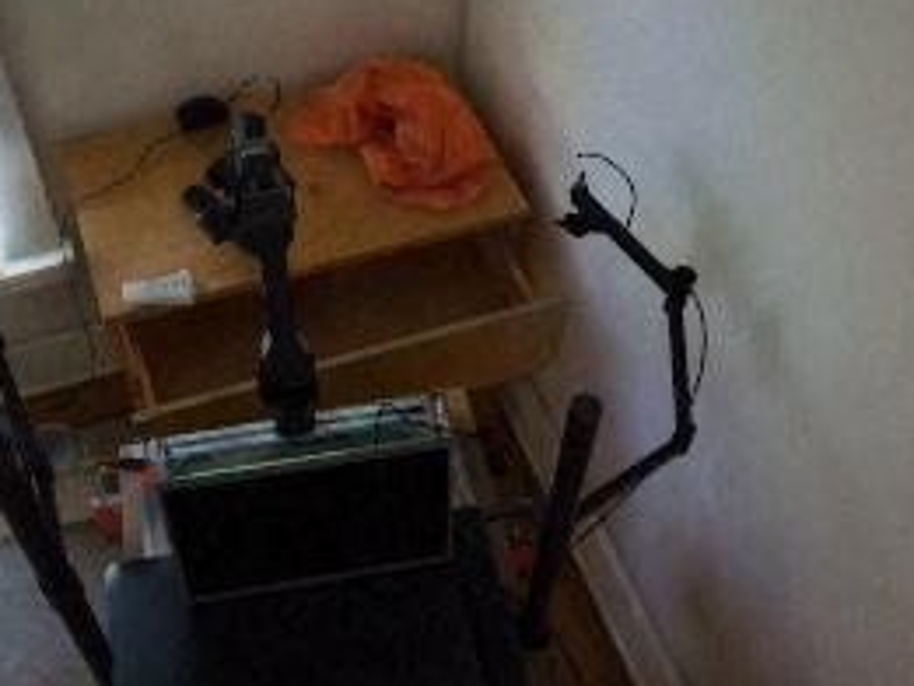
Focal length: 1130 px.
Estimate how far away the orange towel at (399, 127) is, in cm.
224.8
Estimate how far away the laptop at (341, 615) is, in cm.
143.4
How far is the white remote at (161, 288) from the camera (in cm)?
194.9
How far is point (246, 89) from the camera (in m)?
2.32
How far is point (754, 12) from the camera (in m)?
1.37
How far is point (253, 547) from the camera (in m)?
1.39
